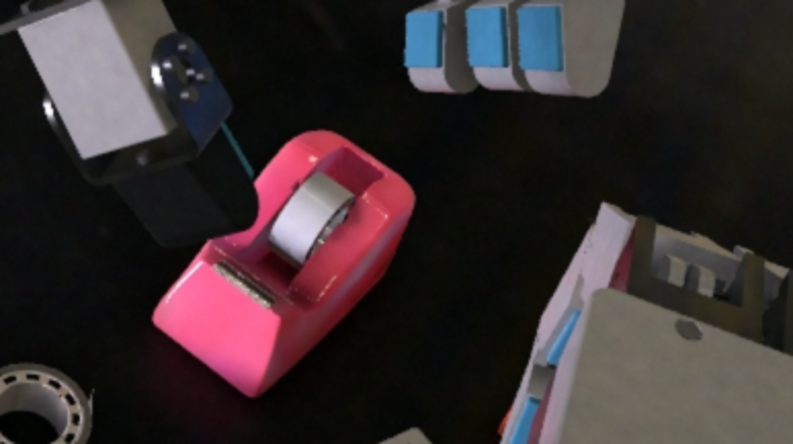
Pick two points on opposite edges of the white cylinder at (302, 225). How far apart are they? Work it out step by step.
Physical size ≈ 3.5 cm
Edges: (279, 255), (337, 182)
Size in pixels = sqrt((337 - 279)^2 + (255 - 182)^2) = 93 px
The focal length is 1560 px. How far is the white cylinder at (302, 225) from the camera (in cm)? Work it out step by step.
Depth = focal length * physical size / size in pixels = 1560 * 3.5 / 93 = 58.7 cm
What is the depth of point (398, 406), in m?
0.574
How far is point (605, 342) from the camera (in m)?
0.284
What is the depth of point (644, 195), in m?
0.697
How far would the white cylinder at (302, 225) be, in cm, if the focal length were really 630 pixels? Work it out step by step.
Depth = focal length * physical size / size in pixels = 630 * 3.5 / 93 = 23.7 cm
